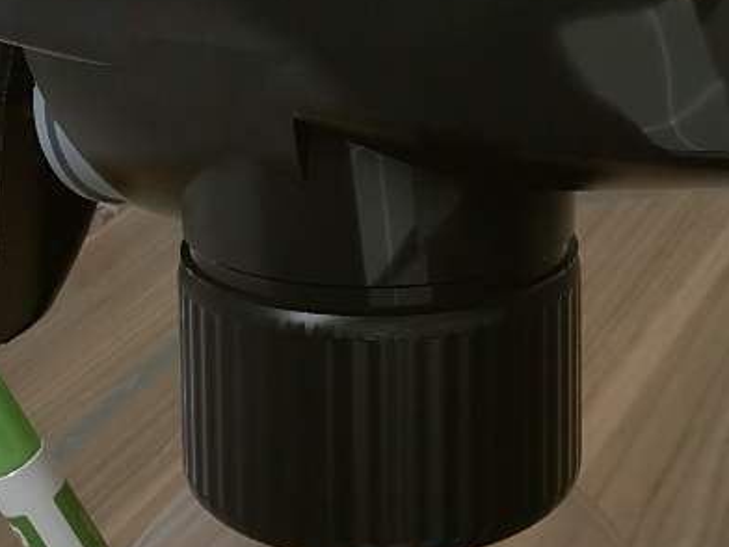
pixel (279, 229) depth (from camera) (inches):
2.8
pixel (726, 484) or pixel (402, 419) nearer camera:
pixel (402, 419)
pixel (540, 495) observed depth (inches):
3.2
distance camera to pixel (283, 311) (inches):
2.9
